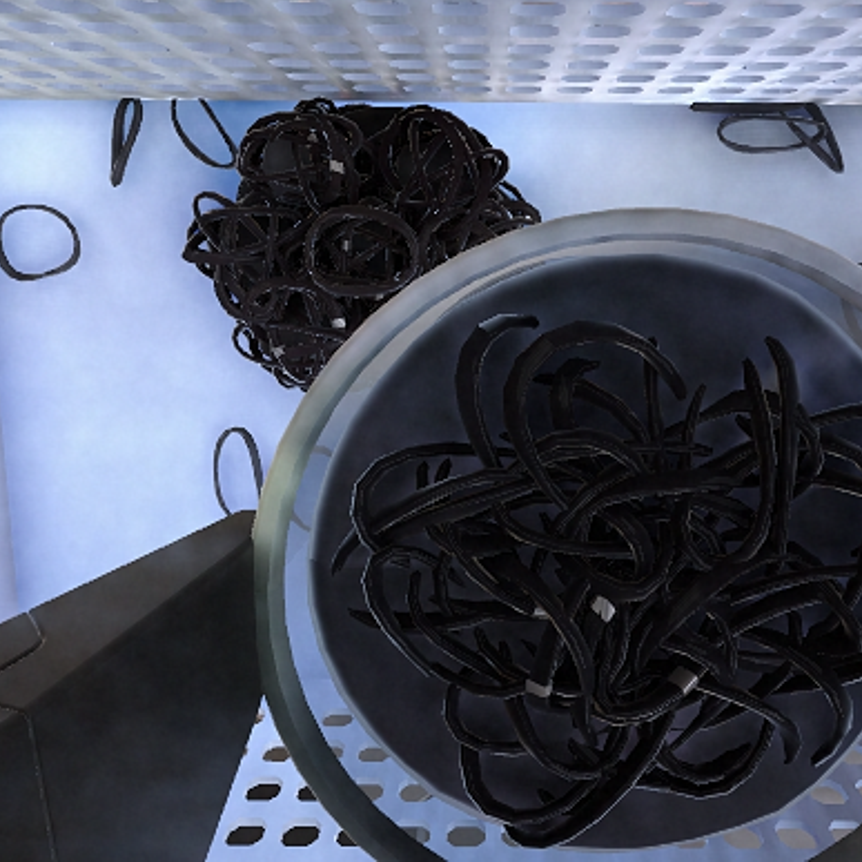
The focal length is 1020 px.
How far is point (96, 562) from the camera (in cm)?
25.1
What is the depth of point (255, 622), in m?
0.101
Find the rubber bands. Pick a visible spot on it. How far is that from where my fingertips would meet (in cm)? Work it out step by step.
Where the fingertips would meet: at (611, 555), depth ~ 11.5 cm
Rubber bands: at (526, 491), depth ~ 10.6 cm
Forward = object depth - fingertip depth = 10.6 - 11.5 = -0.9 cm
Right of the fingertips ~ -1.0 cm
Down from the fingertips ~ -0.8 cm
Total distance = sqrt(forward**2 + right**2 + down**2) = sqrt((-0.9)**2 + (-1.0)**2 + (-0.8)**2) = 1.6 cm
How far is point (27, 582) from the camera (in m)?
0.252
